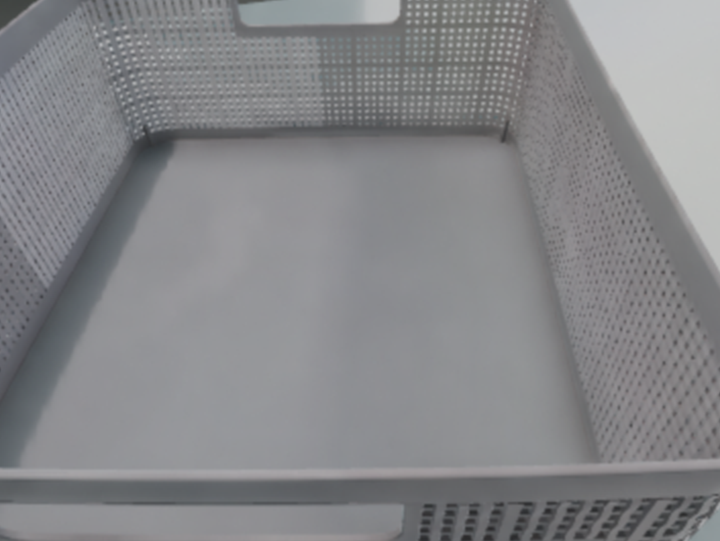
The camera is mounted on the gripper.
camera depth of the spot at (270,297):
36.1 centimeters
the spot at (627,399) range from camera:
24.9 centimeters
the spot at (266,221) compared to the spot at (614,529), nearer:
the spot at (614,529)
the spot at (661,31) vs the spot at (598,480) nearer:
the spot at (598,480)
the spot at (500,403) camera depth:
30.6 centimeters
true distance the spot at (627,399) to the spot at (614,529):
8.5 centimeters
